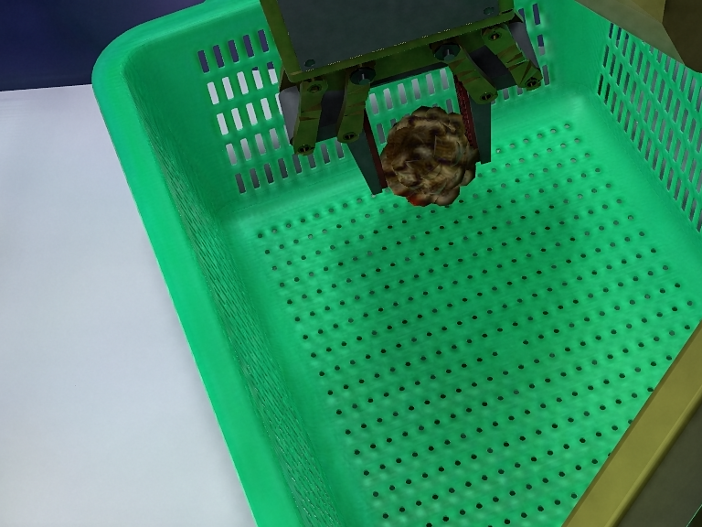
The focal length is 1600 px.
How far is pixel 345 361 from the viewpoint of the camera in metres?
0.71

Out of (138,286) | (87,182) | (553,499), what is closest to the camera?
(553,499)

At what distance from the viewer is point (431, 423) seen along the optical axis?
0.69 meters

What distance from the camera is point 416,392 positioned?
0.70 m

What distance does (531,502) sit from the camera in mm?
652

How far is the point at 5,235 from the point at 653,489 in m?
0.57

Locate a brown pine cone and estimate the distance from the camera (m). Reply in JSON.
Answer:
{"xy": [423, 151], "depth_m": 0.716}

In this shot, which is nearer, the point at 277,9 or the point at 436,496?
the point at 277,9

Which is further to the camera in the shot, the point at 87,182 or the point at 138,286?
the point at 87,182

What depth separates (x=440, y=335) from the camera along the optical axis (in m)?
0.72

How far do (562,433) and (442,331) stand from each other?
0.255ft

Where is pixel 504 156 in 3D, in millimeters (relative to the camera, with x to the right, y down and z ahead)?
(75, -52, 787)

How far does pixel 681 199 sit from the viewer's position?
2.405ft

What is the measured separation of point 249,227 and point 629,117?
0.643 ft

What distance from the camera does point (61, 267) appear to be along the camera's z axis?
30.87 inches

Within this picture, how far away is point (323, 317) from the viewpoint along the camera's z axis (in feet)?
2.41

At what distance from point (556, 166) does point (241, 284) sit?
164 millimetres

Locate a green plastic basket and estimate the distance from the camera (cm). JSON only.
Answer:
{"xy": [156, 81], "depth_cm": 73.5}

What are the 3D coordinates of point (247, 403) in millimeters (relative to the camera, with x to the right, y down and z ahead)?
(-37, 51, 576)
